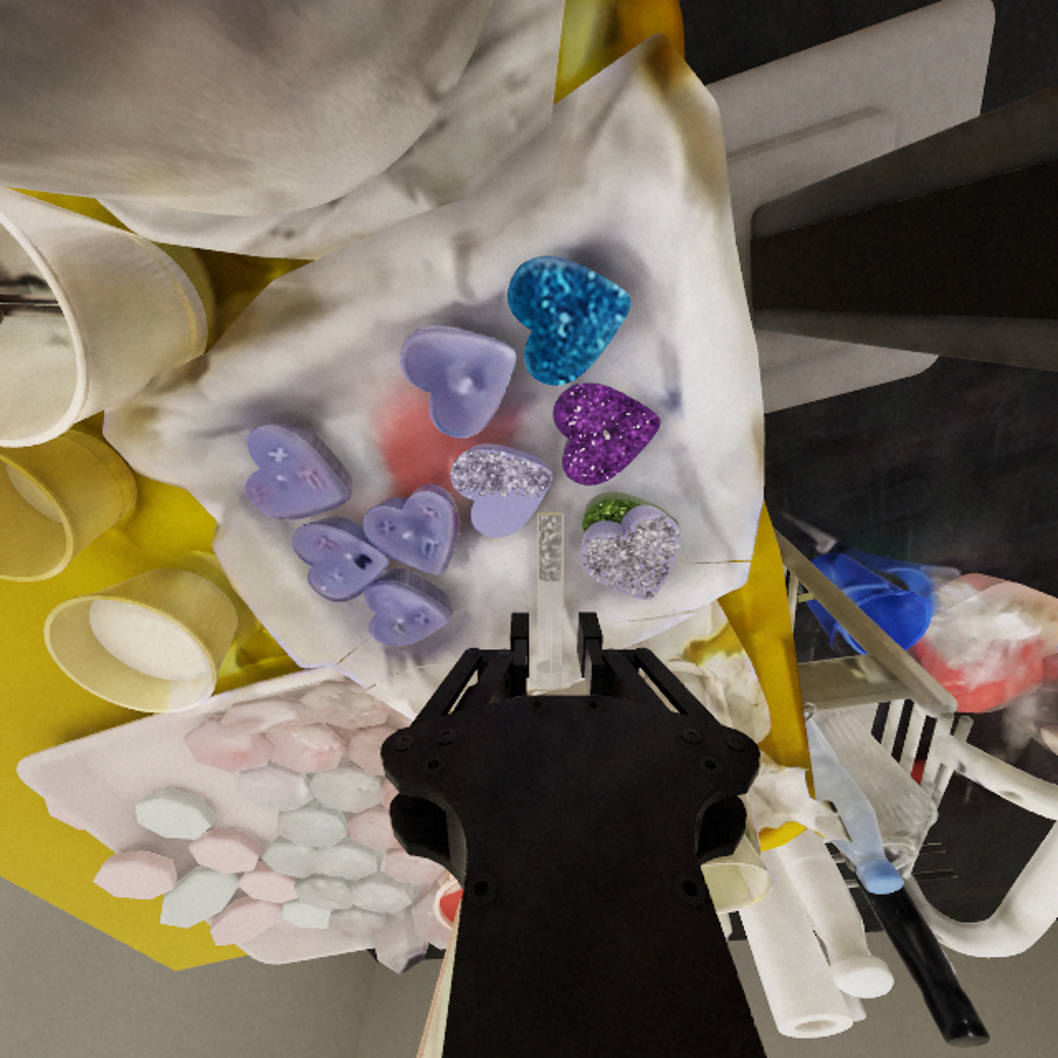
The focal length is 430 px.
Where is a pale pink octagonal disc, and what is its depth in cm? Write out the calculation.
Position in the image: (220, 738)
Edges: (190, 732), (269, 761)
Span in pixels = √((269 - 190)² + (761 - 732)²) = 84 px
Physical span ≈ 4.6 cm
Depth = focal length · physical span / span in pixels = 430 · 4.6 / 84 = 23.5 cm
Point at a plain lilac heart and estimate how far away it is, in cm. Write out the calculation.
Position in the image: (433, 364)
Edges: (400, 362), (502, 396)
Span in pixels = √((502 - 400)² + (396 - 362)²) = 108 px
Physical span ≈ 3.5 cm
Depth = focal length · physical span / span in pixels = 430 · 3.5 / 108 = 13.9 cm
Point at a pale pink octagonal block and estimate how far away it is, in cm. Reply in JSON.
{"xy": [228, 855], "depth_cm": 30.9}
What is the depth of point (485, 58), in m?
0.087
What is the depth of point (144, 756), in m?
0.271
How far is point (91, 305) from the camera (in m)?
0.108
